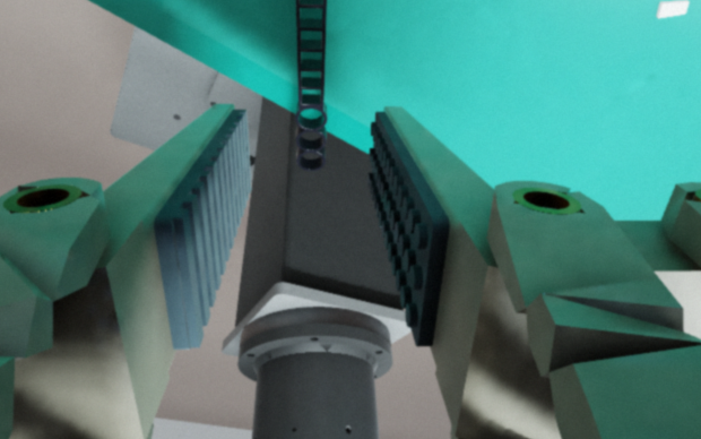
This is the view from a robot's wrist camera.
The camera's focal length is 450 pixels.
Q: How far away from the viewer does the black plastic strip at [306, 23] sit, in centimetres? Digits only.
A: 11.2
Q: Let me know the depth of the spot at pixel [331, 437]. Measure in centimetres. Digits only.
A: 32.2
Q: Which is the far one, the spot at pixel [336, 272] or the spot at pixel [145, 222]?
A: spot at pixel [336, 272]
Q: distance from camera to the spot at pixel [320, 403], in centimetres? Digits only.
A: 33.4
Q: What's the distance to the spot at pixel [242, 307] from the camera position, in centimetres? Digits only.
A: 43.5
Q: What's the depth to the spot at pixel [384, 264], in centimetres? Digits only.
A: 42.8
